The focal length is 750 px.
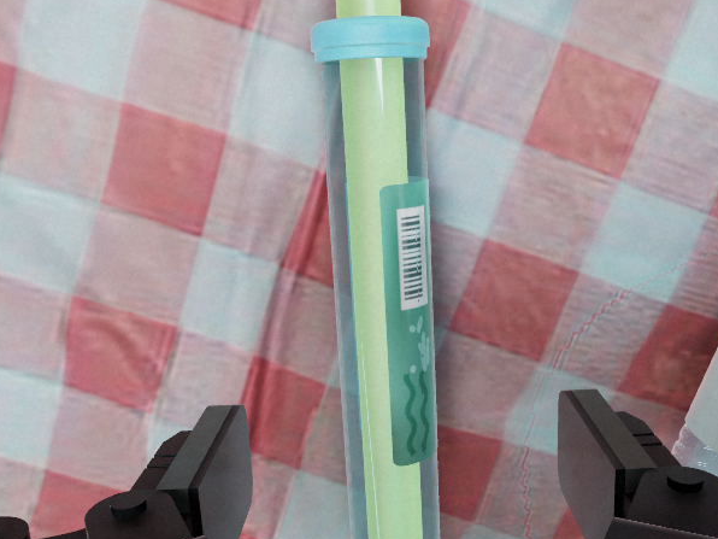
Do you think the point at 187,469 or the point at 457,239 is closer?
the point at 187,469

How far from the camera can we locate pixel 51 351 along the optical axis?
0.802 feet

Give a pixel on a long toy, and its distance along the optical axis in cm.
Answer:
[377, 397], 21.3 cm

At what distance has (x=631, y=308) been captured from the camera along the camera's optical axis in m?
0.236

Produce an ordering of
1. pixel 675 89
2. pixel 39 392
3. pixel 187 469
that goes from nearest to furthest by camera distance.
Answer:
pixel 187 469, pixel 675 89, pixel 39 392

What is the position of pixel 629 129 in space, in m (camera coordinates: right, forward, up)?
(0.082, 0.224, 0.042)

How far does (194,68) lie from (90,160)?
0.139ft

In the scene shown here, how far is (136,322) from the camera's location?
0.792ft

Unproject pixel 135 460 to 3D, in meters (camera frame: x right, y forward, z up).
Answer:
(-0.074, 0.251, -0.063)

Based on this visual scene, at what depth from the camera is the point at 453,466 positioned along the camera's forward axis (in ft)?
0.816

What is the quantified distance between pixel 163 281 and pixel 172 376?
3.2 cm

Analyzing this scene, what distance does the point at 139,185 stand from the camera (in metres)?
0.232

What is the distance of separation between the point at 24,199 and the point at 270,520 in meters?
0.130

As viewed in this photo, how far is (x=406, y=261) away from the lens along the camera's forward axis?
0.675 feet

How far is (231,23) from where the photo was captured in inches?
8.73

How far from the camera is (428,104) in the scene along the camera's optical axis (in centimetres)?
22.5

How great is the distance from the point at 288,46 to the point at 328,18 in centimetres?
1.4

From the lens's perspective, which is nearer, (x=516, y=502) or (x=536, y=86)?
(x=536, y=86)
